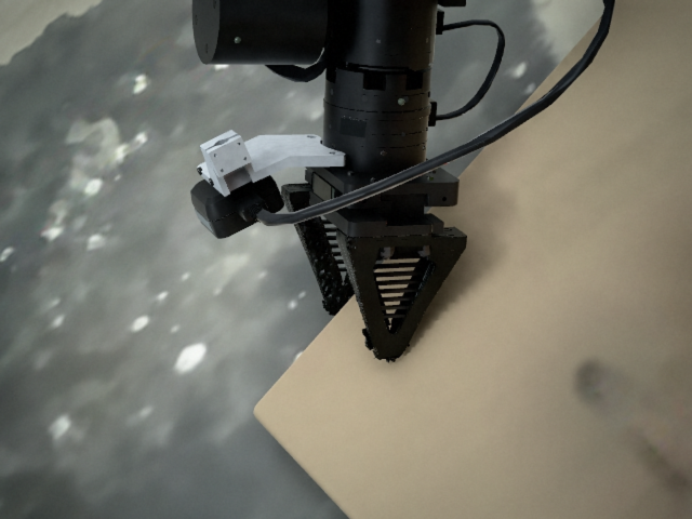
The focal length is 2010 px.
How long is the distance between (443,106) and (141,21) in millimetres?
325

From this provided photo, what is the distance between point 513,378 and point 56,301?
0.411 metres

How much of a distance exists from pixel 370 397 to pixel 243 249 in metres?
0.199

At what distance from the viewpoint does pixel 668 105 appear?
1.075 metres

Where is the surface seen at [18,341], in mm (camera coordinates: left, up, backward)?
(218, -54, -1339)

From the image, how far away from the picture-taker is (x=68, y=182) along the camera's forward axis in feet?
4.594

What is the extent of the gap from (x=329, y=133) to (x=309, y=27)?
6.9cm

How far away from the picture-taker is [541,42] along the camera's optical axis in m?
1.195

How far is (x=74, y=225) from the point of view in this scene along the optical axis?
53.95 inches

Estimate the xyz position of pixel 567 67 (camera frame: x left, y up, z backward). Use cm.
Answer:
(-12.5, 10.8, -113.5)

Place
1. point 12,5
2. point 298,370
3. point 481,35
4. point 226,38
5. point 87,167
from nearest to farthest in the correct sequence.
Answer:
point 226,38 → point 298,370 → point 481,35 → point 87,167 → point 12,5

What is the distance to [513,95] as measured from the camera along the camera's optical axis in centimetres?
118.5

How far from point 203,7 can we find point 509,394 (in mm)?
257

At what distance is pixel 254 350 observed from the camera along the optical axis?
120.0 cm

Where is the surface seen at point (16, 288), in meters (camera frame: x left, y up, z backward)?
(0.225, -0.020, -1.371)

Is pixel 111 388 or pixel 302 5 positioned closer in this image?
pixel 302 5

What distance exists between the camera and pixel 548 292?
3.461ft

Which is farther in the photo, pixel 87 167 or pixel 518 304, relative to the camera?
pixel 87 167

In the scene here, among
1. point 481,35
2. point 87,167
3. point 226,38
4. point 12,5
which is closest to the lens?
point 226,38

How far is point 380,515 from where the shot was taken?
104.2 cm

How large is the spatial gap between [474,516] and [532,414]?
0.060m

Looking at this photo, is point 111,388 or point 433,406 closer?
point 433,406

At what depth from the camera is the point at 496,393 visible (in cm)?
103.9
